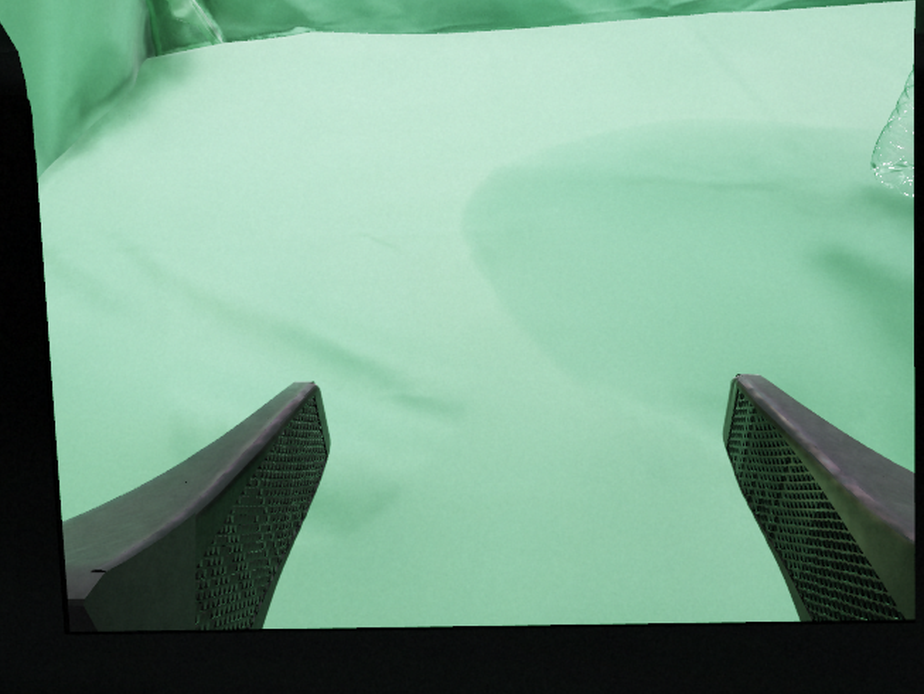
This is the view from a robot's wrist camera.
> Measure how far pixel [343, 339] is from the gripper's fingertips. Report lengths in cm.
20.7
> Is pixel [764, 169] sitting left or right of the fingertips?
right
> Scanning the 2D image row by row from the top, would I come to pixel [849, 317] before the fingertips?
yes
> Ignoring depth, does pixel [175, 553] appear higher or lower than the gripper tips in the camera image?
lower
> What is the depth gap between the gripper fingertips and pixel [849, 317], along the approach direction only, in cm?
16.6
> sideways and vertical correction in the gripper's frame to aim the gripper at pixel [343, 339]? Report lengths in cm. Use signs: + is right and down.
-10.2, 7.2
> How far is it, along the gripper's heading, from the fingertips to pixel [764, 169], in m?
0.307
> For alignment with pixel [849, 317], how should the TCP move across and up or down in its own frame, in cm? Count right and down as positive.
18.1, 5.7
